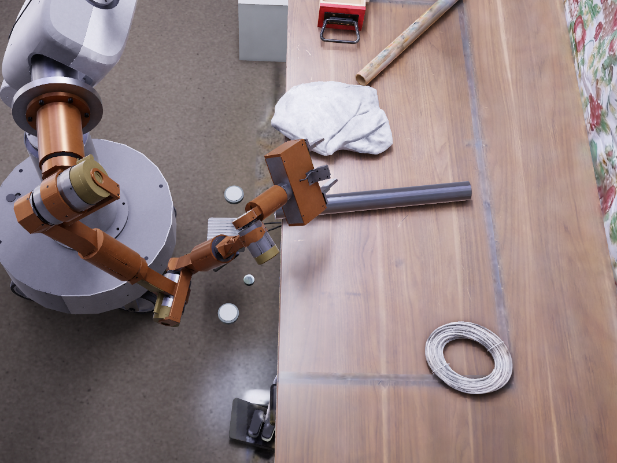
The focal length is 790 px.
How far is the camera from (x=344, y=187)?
1844mm

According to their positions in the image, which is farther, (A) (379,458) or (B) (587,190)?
(B) (587,190)

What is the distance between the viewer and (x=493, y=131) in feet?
6.376

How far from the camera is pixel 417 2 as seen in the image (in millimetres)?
2120

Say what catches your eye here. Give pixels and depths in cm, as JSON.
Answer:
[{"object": "coiled cord", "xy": [443, 373], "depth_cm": 163.5}, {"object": "long mottled tube", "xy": [382, 62], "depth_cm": 197.7}, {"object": "shiny dark grey cylinder", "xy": [336, 199], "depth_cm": 177.6}, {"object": "drawer", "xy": [345, 11], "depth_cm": 199.0}]

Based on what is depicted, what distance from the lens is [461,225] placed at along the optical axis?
1818 mm

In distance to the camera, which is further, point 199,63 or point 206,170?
point 199,63

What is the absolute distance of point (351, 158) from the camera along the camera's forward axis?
188.2 centimetres

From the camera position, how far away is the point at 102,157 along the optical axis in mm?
2464

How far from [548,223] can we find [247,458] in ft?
3.818

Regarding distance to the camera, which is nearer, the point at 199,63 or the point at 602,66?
the point at 602,66

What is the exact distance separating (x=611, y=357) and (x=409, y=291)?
444 millimetres

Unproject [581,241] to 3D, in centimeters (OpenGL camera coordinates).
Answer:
(61.9, -2.3, -181.9)

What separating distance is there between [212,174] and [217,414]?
86.7 cm

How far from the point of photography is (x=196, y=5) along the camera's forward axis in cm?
320.6

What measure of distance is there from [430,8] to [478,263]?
714mm

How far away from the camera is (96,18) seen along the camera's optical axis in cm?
149.5

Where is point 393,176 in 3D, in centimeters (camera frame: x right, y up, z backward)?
(19.9, 12.9, -186.7)
